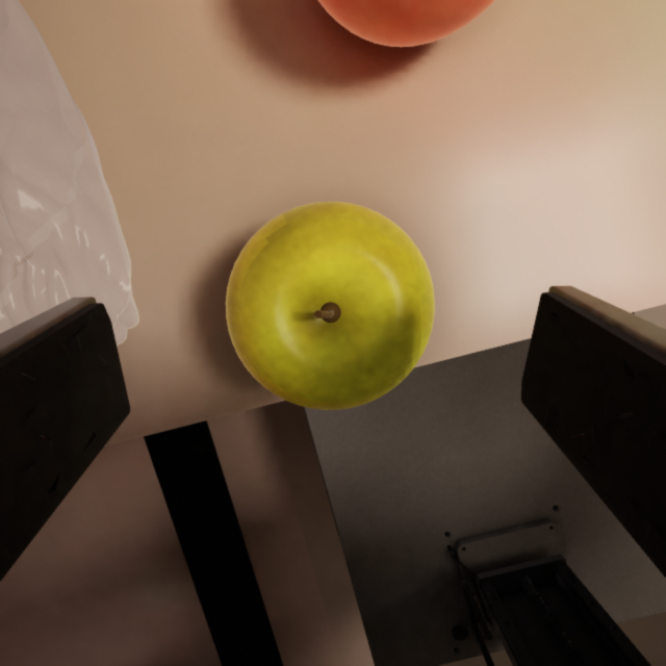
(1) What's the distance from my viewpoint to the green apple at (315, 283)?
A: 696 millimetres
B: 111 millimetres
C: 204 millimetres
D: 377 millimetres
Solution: B
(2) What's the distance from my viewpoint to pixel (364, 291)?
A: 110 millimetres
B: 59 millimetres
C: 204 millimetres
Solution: A
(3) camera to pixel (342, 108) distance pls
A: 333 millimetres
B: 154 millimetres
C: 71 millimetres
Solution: B
